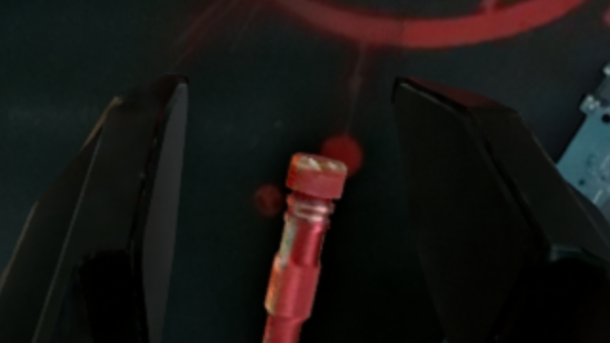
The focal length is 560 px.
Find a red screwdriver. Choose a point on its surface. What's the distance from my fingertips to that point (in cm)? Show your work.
Where the fingertips would meet: at (296, 86), depth ≈ 10.9 cm
Red screwdriver: at (286, 311), depth ≈ 15.4 cm
Ahead = object depth - fingertip depth = 15.4 - 10.9 = 4.5 cm
Right of the fingertips ≈ 0.3 cm
Down from the fingertips ≈ 6.1 cm
Total distance = √(ahead² + right² + down²) = √(4.5² + 0.3² + 6.1²) = 7.6 cm
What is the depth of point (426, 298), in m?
0.163
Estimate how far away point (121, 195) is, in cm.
6.4
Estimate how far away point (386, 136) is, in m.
0.162
